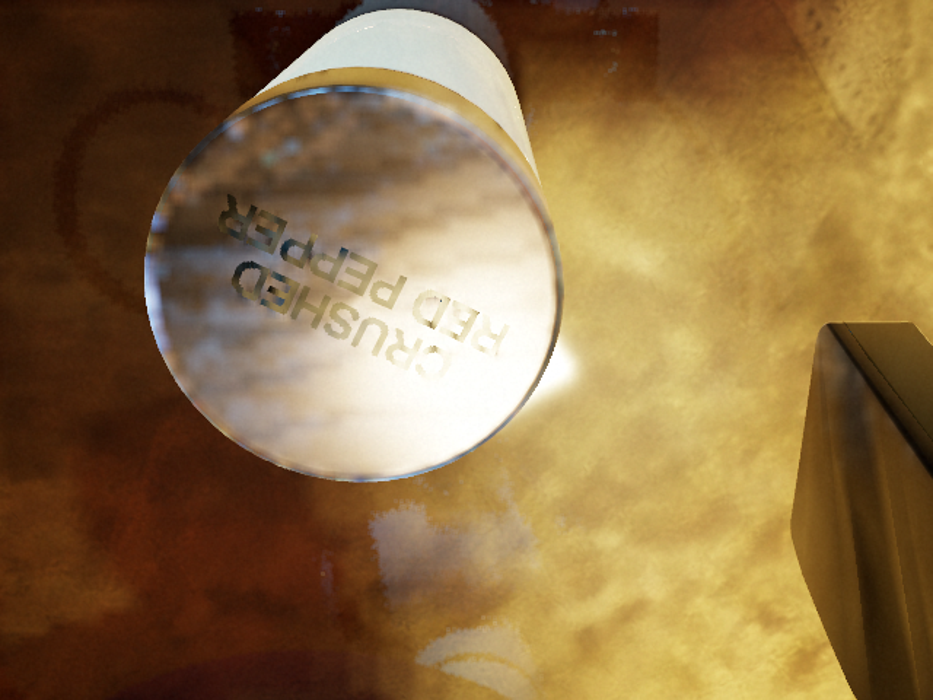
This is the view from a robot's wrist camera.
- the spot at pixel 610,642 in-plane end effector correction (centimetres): right: 3.8 and down: 11.9
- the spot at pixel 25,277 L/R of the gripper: left
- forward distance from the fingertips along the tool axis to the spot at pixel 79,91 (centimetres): 11.1
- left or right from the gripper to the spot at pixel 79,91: left
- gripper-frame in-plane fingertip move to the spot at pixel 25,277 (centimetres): left: 7.7 and down: 3.6
